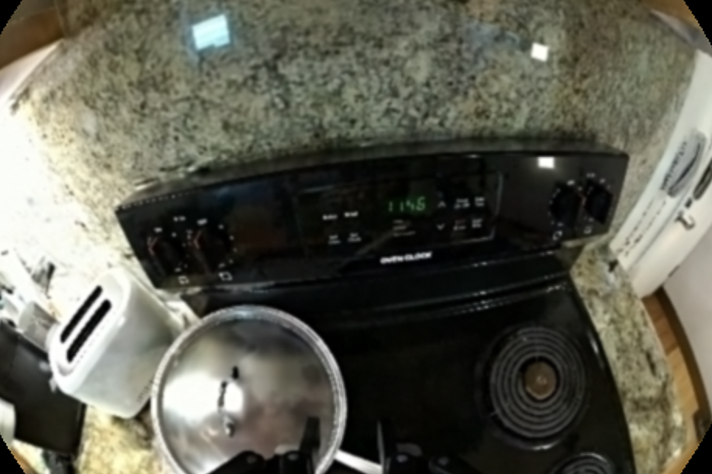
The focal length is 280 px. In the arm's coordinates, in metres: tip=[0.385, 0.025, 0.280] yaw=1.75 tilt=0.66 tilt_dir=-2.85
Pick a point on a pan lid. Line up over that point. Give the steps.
Pan lid: at (209, 401)
Where the gripper would land: (367, 437)
Gap right in the image ≈ -0.219 m
Gap up in the image ≈ 0.029 m
Image right, in the arm's axes = (cos(yaw), sin(yaw)) = (cos(1.75), sin(1.75)) = (-0.178, 0.984)
Image up, in the arm's axes = (-sin(yaw), cos(yaw)) = (-0.984, -0.178)
Move = gap right · image right + gap up · image up = -0.219 · (-0.178, 0.984) + 0.029 · (-0.984, -0.178) = (0.010, -0.221) m
Target = tip + move = (0.385, 0.025) + (0.010, -0.221) = (0.395, -0.196) m
Length of the move = √(0.010² + (-0.221)²) = 0.221 m
Lined up before moving (within 0.02 m)? 0.221 ≥ 0.02, so no
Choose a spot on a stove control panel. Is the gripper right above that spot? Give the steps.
Stove control panel: at (384, 233)
Where the gripper would land: (367, 437)
Gap right in the image ≈ 0.033 m
Gap up in the image ≈ 0.207 m
Image right, in the arm's axes = (cos(yaw), sin(yaw)) = (cos(1.75), sin(1.75)) = (-0.178, 0.984)
Image up, in the arm's axes = (-sin(yaw), cos(yaw)) = (-0.984, -0.178)
Move = gap right · image right + gap up · image up = 0.033 · (-0.178, 0.984) + 0.207 · (-0.984, -0.178) = (-0.210, -0.004) m
Target = tip + move = (0.385, 0.025) + (-0.210, -0.004) = (0.175, 0.021) m
Length of the move = √((-0.210)² + (-0.004)²) = 0.210 m
Lined up (within 0.02 m)? 0.210 ≥ 0.02, so no
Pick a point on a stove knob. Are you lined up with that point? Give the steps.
Stove knob: at (212, 247)
Where the gripper would land: (367, 437)
Gap right in the image ≈ -0.165 m
Gap up in the image ≈ 0.182 m
Image right, in the arm's axes = (cos(yaw), sin(yaw)) = (cos(1.75), sin(1.75)) = (-0.178, 0.984)
Image up, in the arm's axes = (-sin(yaw), cos(yaw)) = (-0.984, -0.178)
Move = gap right · image right + gap up · image up = -0.165 · (-0.178, 0.984) + 0.182 · (-0.984, -0.178) = (-0.150, -0.195) m
Target = tip + move = (0.385, 0.025) + (-0.150, -0.195) = (0.235, -0.170) m
Length of the move = √((-0.150)² + (-0.195)²) = 0.246 m
Lined up (within 0.02 m)? 0.246 ≥ 0.02, so no
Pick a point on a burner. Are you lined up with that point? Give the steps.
Burner: at (540, 378)
Where the gripper would land: (367, 437)
Gap right in the image ≈ 0.279 m
Gap up in the image ≈ 0.049 m
Image right, in the arm's axes = (cos(yaw), sin(yaw)) = (cos(1.75), sin(1.75)) = (-0.178, 0.984)
Image up, in the arm's axes = (-sin(yaw), cos(yaw)) = (-0.984, -0.178)
Move = gap right · image right + gap up · image up = 0.279 · (-0.178, 0.984) + 0.049 · (-0.984, -0.178) = (-0.098, 0.266) m
Target = tip + move = (0.385, 0.025) + (-0.098, 0.266) = (0.287, 0.291) m
Length of the move = √((-0.098)² + 0.266²) = 0.283 m
Lined up (within 0.02 m)? 0.283 ≥ 0.02, so no
